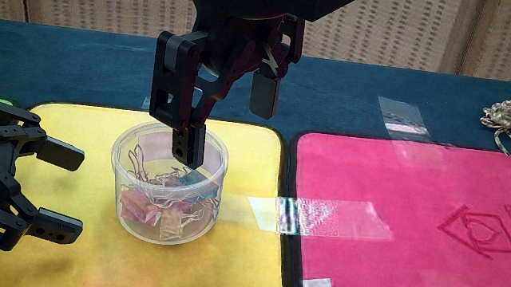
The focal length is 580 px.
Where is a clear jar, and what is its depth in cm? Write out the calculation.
Location: (162, 229)
Edges: (115, 209), (218, 213)
Apparent size = sqrt((218 - 115)^2 + (213 - 209)^2) = 103 px
Physical size ≈ 8.9 cm
Depth = focal length * physical size / apparent size = 580 * 8.9 / 103 = 50.1 cm
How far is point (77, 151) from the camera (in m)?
0.529
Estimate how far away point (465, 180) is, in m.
0.634
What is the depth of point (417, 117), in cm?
73.5
